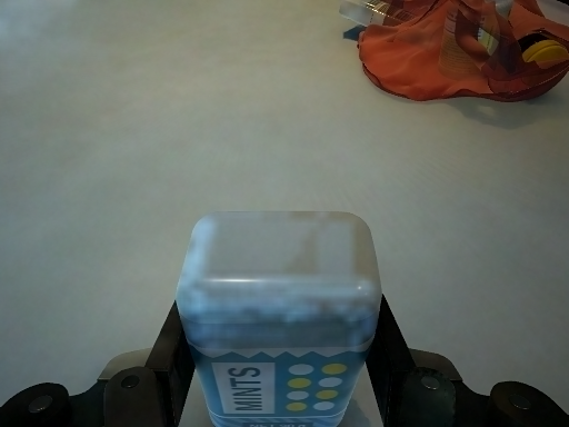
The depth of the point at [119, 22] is 0.51 m.
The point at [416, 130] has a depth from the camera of 0.34 m.
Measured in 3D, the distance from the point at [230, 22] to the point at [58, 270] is 0.40 m.
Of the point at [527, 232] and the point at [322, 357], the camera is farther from the point at [527, 232].
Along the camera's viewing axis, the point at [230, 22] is 0.51 m out.
